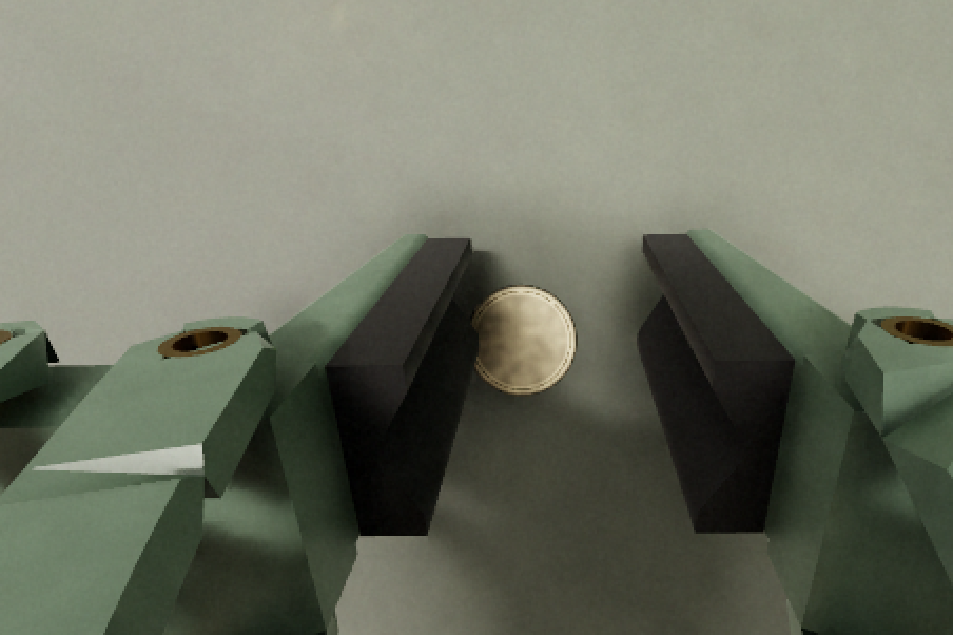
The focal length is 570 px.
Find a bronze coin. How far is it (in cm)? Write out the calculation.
Location: (532, 363)
Edge pixels: (519, 284), (529, 394)
Size in the image = √((529 − 519)² + (394 − 284)²) = 110 px
Actual size ≈ 2.2 cm
Depth = focal length × actual size / size in the image = 570 × 2.2 / 110 = 11.4 cm
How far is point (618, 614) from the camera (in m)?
0.123
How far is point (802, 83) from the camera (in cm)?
11.2
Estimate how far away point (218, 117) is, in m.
0.114
